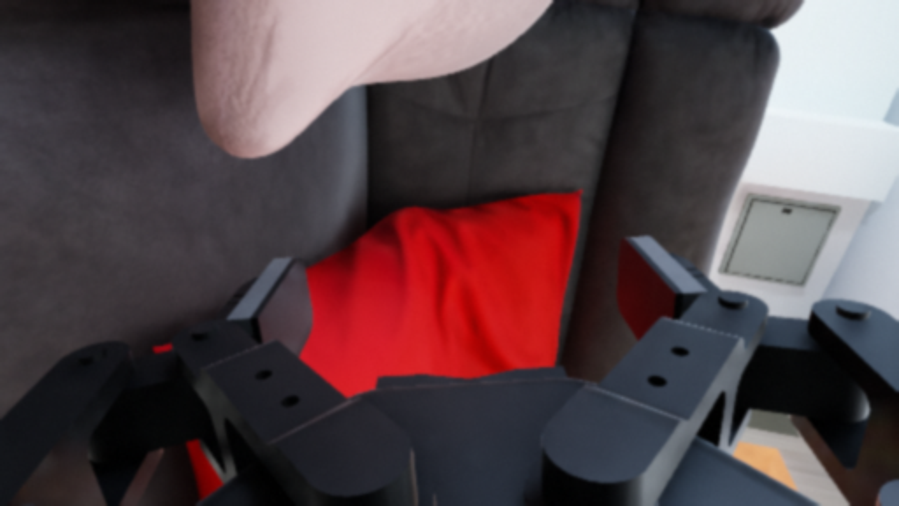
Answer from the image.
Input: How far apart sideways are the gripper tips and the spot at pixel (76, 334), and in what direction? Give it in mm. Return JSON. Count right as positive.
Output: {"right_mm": -177}
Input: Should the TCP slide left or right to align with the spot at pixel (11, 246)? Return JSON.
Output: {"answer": "left"}
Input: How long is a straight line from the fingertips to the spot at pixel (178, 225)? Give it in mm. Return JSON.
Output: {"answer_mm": 202}
